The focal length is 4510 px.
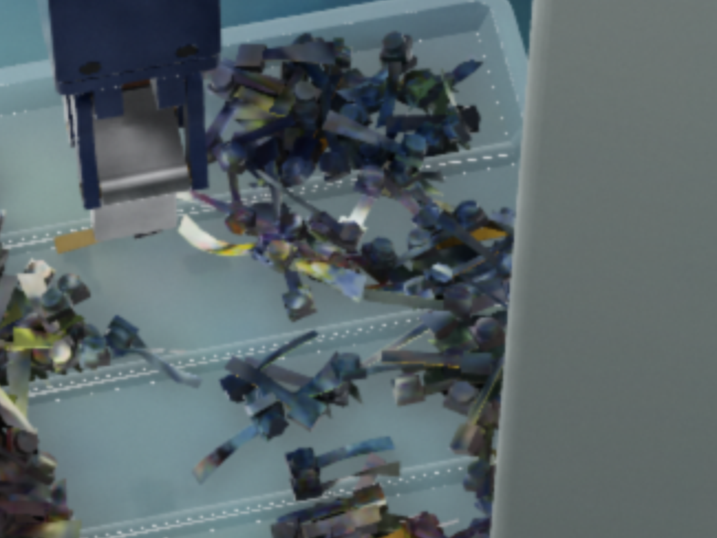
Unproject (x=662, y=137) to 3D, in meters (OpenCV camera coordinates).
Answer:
(0.044, -0.019, 0.650)

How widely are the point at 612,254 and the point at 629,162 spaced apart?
0.091ft

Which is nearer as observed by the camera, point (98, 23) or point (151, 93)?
point (98, 23)

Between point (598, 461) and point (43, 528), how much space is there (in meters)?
0.43

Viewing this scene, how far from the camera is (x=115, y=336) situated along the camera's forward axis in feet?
3.86

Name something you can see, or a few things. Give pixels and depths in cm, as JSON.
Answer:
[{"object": "light grey post", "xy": [715, 168], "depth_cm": 65.2}]

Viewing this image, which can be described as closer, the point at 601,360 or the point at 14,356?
the point at 601,360

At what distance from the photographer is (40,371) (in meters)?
1.18

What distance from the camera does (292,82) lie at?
1218 mm

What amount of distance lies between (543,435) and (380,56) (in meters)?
0.49

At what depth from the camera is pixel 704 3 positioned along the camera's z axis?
61.7cm

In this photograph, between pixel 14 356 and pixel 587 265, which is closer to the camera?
pixel 587 265

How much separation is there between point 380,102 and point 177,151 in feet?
0.39

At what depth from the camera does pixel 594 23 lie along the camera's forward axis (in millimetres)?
631

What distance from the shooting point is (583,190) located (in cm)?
67.0

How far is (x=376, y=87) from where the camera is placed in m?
1.22

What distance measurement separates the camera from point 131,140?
111.5 centimetres

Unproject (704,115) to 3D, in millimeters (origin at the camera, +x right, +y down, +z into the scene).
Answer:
(49, -22, 641)
